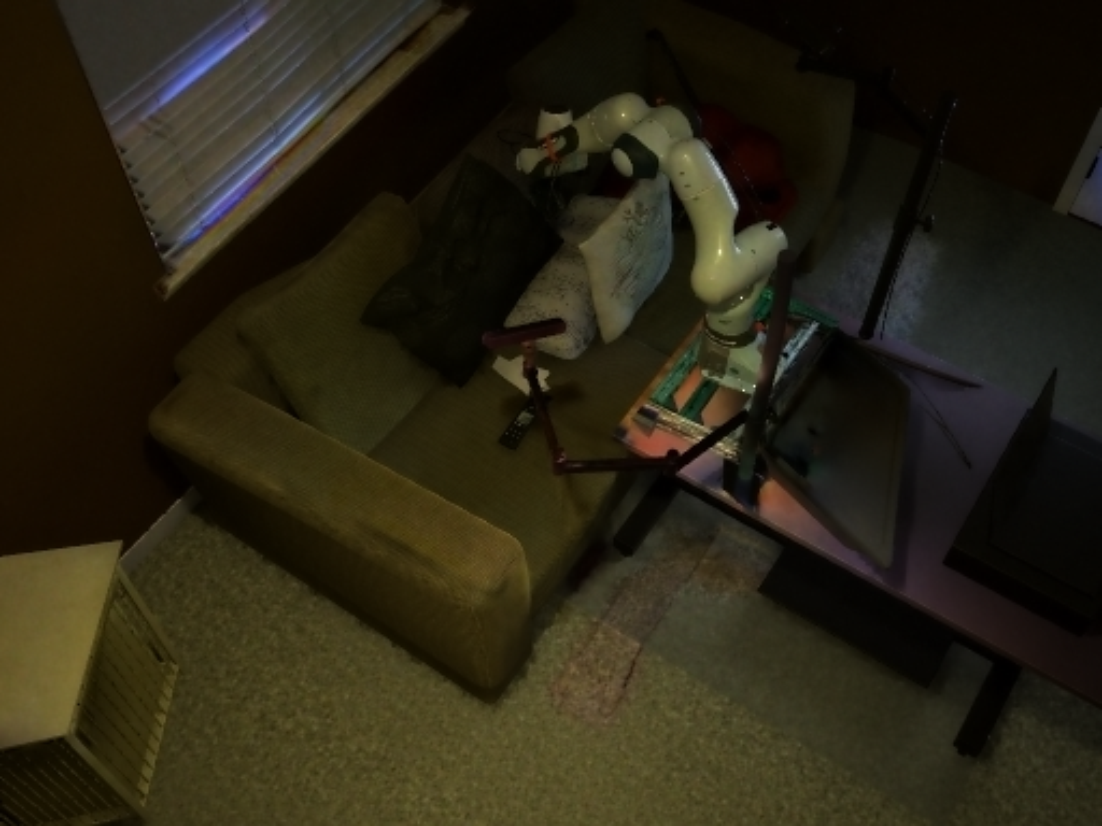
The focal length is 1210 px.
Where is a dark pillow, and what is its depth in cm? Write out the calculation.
Location: (457, 259)
Opposite edges: (411, 352), (518, 191)
Apparent size = sqrt((518 - 411)^2 + (352 - 191)^2) = 193 px
Physical size ≈ 49.9 cm
Distance = focal length * physical size / apparent size = 1210 * 49.9 / 193 = 312.8 cm
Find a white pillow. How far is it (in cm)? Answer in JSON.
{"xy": [638, 244], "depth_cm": 323.8}
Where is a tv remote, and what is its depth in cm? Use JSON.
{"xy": [530, 411], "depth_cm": 326.8}
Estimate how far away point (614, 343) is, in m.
3.416
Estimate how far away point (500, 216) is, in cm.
308.5
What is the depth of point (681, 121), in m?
2.653
